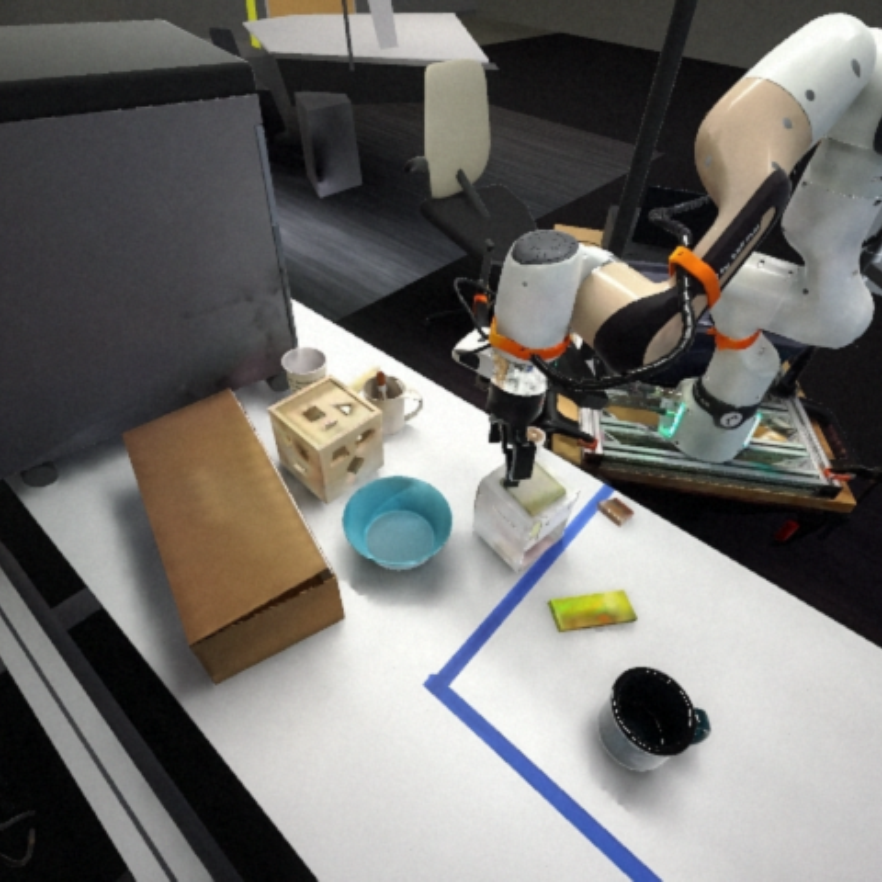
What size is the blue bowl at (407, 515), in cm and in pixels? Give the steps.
Physical size ≈ 16.7 cm
Opposite edges: (363, 554), (431, 486)
Size in pixels = √((431 − 363)² + (554 − 486)²) = 96 px
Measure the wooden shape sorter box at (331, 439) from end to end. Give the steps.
Physical size ≈ 20.2 cm
Opposite edges: (298, 391), (361, 481)
Size in pixels = √((361 − 298)² + (481 − 391)²) = 110 px
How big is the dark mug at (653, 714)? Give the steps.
Physical size ≈ 12.5 cm
Opposite edges: (611, 755), (681, 689)
Size in pixels = √((681 − 611)² + (755 − 689)²) = 96 px
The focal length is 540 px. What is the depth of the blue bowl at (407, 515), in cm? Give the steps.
Depth = focal length × physical size ÷ size in pixels = 540 × 16.7 ÷ 96 = 93.9 cm
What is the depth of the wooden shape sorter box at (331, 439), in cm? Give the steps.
Depth = focal length × physical size ÷ size in pixels = 540 × 20.2 ÷ 110 = 99.2 cm
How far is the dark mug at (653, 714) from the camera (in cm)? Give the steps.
Depth = focal length × physical size ÷ size in pixels = 540 × 12.5 ÷ 96 = 70.3 cm
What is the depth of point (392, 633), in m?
0.81
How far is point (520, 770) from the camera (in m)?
0.69
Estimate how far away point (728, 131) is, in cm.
56.8
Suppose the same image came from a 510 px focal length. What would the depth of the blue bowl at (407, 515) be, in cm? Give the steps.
Depth = focal length × physical size ÷ size in pixels = 510 × 16.7 ÷ 96 = 88.7 cm
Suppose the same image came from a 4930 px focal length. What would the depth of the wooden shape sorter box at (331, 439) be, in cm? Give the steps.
Depth = focal length × physical size ÷ size in pixels = 4930 × 20.2 ÷ 110 = 905.3 cm
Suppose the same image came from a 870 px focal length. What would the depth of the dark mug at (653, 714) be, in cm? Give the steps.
Depth = focal length × physical size ÷ size in pixels = 870 × 12.5 ÷ 96 = 113.3 cm
